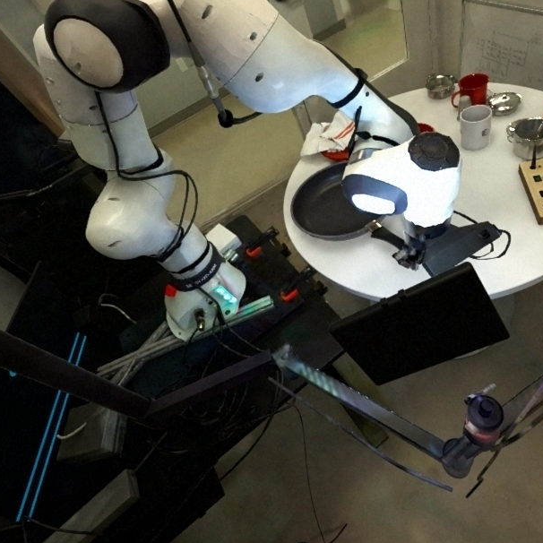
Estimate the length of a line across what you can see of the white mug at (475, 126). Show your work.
Actual size ~ 12.4 cm
Edges: (475, 105), (475, 150)
Size in the image = 150 - 105 = 45 px
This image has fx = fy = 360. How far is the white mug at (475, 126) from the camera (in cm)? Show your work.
Distance = focal length * actual size / size in the image = 360 * 12.4 / 45 = 99.2 cm
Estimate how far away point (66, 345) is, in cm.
84.6
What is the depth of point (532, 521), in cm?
107.6
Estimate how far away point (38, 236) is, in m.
1.565
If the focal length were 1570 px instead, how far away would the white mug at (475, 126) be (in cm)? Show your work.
Distance = focal length * actual size / size in the image = 1570 * 12.4 / 45 = 432.6 cm
